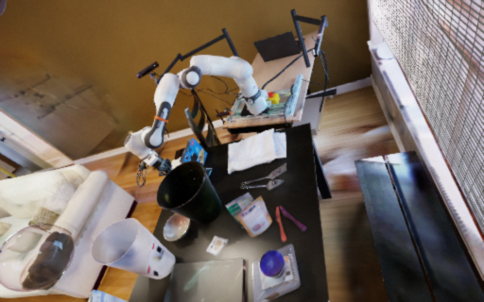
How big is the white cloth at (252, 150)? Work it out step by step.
Physical size ≈ 37.4 cm
Edges: (227, 158), (285, 141)
Size in the image = √((285 − 227)² + (158 − 141)²) = 60 px
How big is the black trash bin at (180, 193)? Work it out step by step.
Physical size ≈ 31.7 cm
Edges: (163, 178), (220, 200)
Size in the image = √((220 − 163)² + (200 − 178)²) = 61 px
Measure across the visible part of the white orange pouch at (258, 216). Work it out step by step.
Physical size ≈ 12.1 cm
Edges: (244, 227), (266, 210)
Size in the image = √((266 − 244)² + (227 − 210)²) = 28 px
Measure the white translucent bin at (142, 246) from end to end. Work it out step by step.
Physical size ≈ 36.8 cm
Edges: (97, 235), (174, 256)
Size in the image = √((174 − 97)² + (256 − 235)²) = 80 px
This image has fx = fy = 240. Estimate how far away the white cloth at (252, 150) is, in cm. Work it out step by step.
Distance = focal length × physical size ÷ size in the image = 240 × 37.4 ÷ 60 = 149.6 cm
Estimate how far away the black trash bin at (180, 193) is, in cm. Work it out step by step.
Distance = focal length × physical size ÷ size in the image = 240 × 31.7 ÷ 61 = 124.7 cm
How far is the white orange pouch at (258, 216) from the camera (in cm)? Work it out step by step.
Distance = focal length × physical size ÷ size in the image = 240 × 12.1 ÷ 28 = 103.7 cm
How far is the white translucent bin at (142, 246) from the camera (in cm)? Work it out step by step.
Distance = focal length × physical size ÷ size in the image = 240 × 36.8 ÷ 80 = 110.4 cm
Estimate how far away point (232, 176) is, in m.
1.447
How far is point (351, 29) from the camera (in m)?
2.170
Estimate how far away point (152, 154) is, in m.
1.355
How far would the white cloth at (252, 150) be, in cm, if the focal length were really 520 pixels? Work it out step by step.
Distance = focal length × physical size ÷ size in the image = 520 × 37.4 ÷ 60 = 324.1 cm
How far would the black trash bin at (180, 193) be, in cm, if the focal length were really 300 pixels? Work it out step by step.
Distance = focal length × physical size ÷ size in the image = 300 × 31.7 ÷ 61 = 155.9 cm
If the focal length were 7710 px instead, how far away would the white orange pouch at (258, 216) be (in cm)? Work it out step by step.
Distance = focal length × physical size ÷ size in the image = 7710 × 12.1 ÷ 28 = 3331.8 cm
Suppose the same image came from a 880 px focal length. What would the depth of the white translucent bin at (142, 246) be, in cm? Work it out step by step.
Distance = focal length × physical size ÷ size in the image = 880 × 36.8 ÷ 80 = 404.8 cm
